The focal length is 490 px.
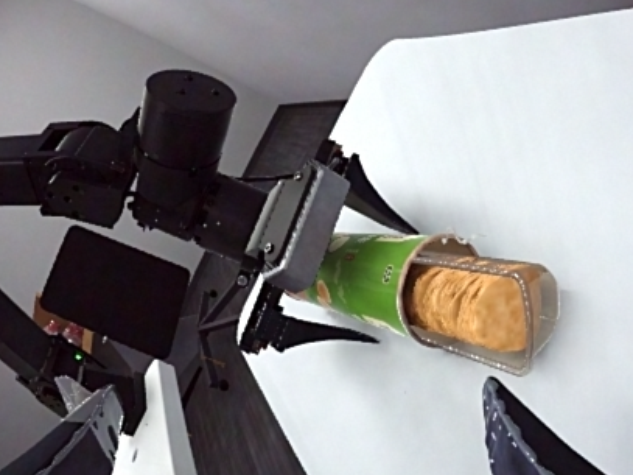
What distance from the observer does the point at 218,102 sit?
0.972ft

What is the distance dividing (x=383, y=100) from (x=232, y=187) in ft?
0.938

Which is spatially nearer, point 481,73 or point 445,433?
point 445,433

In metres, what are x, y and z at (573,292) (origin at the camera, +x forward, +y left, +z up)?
(0.238, -0.140, -0.028)

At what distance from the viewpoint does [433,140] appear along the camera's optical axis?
42.5 cm

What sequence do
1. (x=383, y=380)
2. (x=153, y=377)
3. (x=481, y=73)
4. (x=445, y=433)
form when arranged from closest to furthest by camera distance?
(x=445, y=433) → (x=383, y=380) → (x=481, y=73) → (x=153, y=377)

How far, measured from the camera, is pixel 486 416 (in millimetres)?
102

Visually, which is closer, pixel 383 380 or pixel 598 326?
pixel 598 326

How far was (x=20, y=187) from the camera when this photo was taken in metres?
0.320

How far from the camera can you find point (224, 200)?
1.083ft

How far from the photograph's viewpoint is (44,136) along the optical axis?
32.3cm

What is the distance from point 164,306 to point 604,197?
1788 millimetres

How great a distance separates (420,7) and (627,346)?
1088 mm

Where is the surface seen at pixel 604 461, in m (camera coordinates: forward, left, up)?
(0.179, -0.133, -0.101)

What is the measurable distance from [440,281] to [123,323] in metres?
1.771

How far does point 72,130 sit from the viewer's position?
1.084ft

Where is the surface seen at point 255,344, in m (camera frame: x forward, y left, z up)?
(0.341, 0.044, -0.077)

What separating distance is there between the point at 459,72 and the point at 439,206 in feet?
0.489

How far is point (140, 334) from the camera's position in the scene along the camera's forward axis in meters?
1.823

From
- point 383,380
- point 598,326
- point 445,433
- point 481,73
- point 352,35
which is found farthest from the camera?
point 352,35

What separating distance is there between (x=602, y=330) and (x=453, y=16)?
102.8cm

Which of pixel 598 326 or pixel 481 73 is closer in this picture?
pixel 598 326

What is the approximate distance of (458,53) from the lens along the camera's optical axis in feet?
1.473
